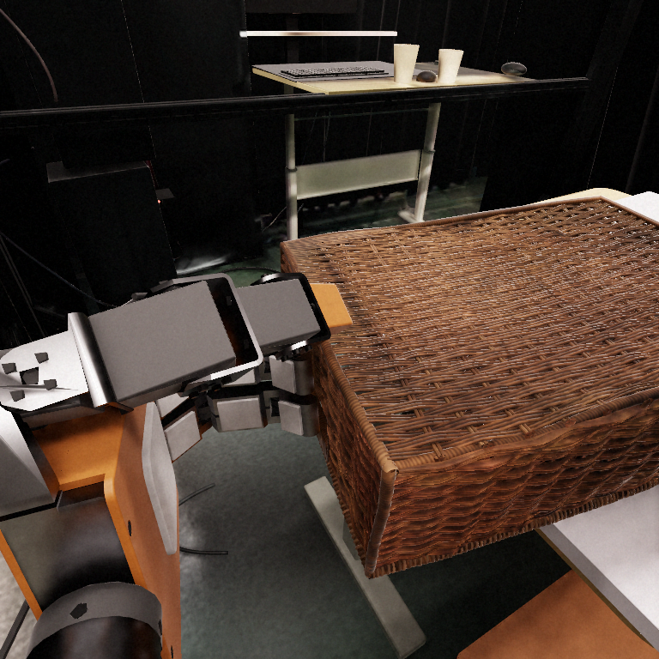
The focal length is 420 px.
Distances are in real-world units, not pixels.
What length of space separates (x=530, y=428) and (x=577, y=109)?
6.105 ft

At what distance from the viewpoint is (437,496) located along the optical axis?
0.227 meters

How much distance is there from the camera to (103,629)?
0.440ft

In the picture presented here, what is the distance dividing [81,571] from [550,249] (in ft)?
1.355

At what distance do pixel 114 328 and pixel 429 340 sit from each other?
0.649 feet

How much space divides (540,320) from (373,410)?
156 millimetres

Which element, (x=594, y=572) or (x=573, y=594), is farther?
(x=573, y=594)

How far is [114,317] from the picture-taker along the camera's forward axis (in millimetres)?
153

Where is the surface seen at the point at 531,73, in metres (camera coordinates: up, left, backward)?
(0.983, -0.776, -1.624)

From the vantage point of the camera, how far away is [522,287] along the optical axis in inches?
13.40

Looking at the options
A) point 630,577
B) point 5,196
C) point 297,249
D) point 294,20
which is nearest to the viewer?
point 630,577

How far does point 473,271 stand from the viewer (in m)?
0.362

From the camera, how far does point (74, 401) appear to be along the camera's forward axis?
0.460 feet

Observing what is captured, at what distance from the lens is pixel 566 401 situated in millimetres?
243

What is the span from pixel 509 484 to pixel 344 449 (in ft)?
0.326

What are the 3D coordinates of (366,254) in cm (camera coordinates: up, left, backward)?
(6.7, -3.3, -38.0)

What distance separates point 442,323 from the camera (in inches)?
11.79

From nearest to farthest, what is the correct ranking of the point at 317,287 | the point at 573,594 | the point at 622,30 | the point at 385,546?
1. the point at 317,287
2. the point at 385,546
3. the point at 573,594
4. the point at 622,30

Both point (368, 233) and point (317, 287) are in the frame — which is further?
point (368, 233)

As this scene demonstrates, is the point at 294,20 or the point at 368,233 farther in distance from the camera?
the point at 294,20

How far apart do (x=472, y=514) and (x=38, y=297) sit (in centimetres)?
128.4

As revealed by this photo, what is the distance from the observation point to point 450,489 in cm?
22.8

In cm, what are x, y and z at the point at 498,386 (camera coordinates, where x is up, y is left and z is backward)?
(-3.4, -10.2, -25.4)
